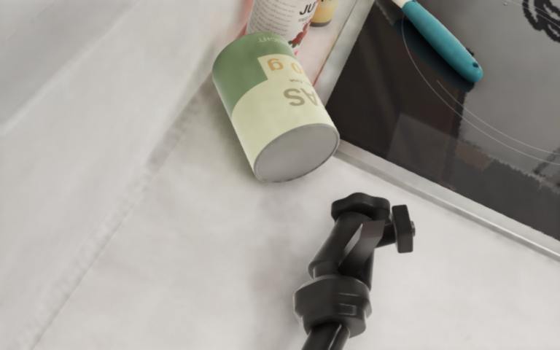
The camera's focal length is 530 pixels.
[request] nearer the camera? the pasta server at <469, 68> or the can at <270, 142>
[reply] the can
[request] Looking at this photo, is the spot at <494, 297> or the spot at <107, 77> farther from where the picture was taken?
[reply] the spot at <494, 297>
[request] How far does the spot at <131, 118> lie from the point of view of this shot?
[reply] approx. 19.2 centimetres
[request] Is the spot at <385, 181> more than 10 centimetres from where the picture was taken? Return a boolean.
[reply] true
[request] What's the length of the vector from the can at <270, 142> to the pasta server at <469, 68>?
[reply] approx. 17.0 centimetres
